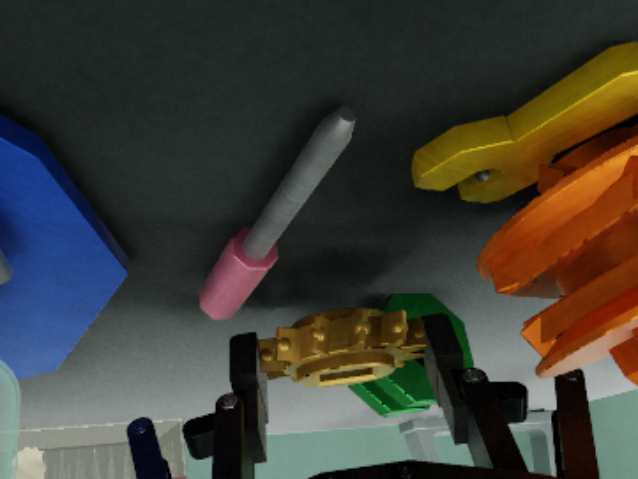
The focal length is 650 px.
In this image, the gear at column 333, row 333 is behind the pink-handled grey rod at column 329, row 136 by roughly 62 mm.
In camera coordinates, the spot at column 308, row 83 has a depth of 105 mm.
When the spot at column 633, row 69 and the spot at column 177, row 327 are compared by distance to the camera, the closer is the spot at column 633, row 69.
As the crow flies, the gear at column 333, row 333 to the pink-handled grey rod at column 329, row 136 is 75 mm.
